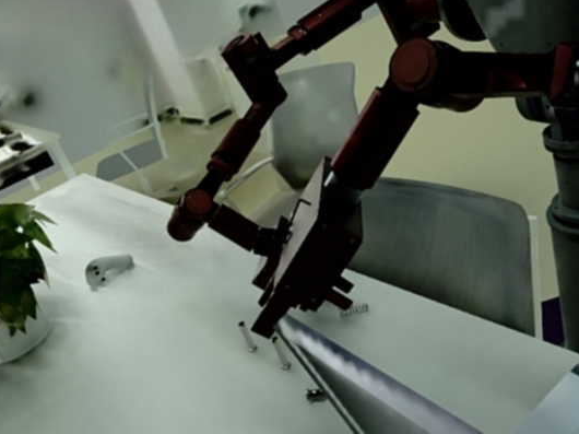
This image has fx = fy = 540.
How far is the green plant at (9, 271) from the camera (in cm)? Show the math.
True size ~ 34.8 cm
Opposite edges: (9, 203), (9, 361)
Apparent size = 361 - 203 = 158 px
Distance from the camera = focal length * true size / apparent size = 540 * 34.8 / 158 = 118.9 cm
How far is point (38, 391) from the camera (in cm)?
105.3
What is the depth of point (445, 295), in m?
0.955
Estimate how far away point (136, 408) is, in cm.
91.9
